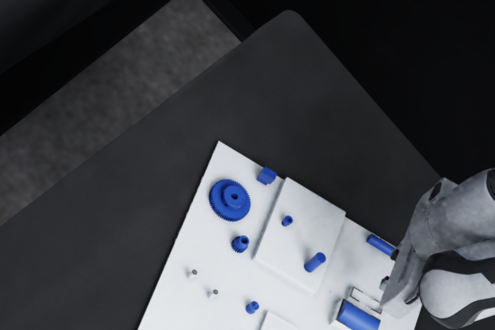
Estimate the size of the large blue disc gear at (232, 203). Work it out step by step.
Physical span ≈ 6.3 cm
Edge pixels: (214, 185), (245, 216)
Span in pixels = √((245 - 214)² + (216 - 185)²) = 44 px
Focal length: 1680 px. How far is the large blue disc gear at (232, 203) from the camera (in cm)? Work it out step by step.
Distance from the camera = focal length × physical span / span in pixels = 1680 × 6.3 / 44 = 240.5 cm
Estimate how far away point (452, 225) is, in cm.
219.6
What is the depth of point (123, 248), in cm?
231.6
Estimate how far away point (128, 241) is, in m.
2.324
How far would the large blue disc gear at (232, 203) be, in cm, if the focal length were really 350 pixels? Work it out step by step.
Distance from the camera = focal length × physical span / span in pixels = 350 × 6.3 / 44 = 50.1 cm
